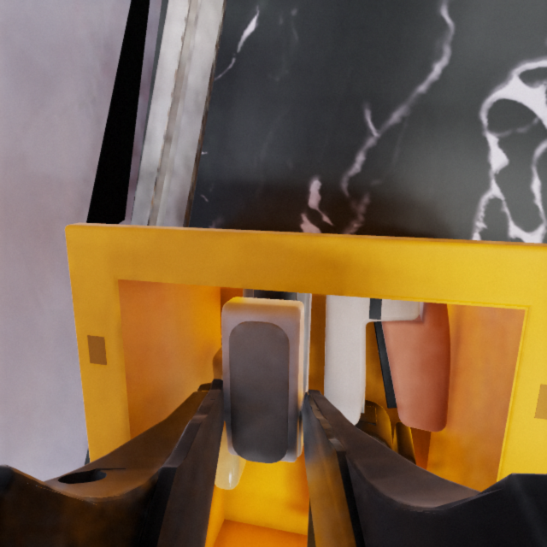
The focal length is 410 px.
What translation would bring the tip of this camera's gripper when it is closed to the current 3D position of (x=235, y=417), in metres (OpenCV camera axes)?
(-0.009, 0.010, -0.003)

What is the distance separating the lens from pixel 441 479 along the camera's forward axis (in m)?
0.072

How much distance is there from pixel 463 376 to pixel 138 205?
0.565 ft

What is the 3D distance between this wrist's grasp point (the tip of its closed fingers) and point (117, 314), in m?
0.053

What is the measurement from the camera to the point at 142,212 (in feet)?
0.718

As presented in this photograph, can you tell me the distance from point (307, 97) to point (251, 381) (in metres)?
0.106

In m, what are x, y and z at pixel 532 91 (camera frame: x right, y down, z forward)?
(0.088, -0.062, 0.140)

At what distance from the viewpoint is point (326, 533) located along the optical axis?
0.099 metres

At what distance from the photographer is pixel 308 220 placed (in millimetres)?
167

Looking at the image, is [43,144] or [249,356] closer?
[249,356]

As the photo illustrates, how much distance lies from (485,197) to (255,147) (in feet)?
0.291

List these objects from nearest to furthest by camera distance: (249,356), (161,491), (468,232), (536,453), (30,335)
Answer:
(161,491) < (536,453) < (249,356) < (468,232) < (30,335)

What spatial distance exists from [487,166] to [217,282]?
11.1 cm

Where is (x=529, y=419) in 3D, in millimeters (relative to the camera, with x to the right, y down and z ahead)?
(55, 31, 89)

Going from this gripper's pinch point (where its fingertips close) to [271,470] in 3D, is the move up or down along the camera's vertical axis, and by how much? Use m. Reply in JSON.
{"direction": "down", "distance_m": 0.057}

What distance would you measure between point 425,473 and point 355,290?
3.8 cm

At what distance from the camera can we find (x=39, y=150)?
165 mm

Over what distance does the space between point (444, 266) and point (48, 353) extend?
0.656 ft

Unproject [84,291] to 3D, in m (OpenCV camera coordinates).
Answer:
(-0.049, 0.004, 0.106)

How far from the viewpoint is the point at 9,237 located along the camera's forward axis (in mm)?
164

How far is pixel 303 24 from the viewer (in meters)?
0.151

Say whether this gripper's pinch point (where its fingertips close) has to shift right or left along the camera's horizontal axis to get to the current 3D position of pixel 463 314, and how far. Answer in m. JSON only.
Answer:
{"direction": "right", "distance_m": 0.064}

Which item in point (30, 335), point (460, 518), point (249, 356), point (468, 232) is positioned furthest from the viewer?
point (30, 335)

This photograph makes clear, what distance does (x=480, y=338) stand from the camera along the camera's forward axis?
113 millimetres

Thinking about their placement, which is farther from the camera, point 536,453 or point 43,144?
point 43,144

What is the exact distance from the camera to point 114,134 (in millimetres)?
187

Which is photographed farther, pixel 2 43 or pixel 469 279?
pixel 2 43
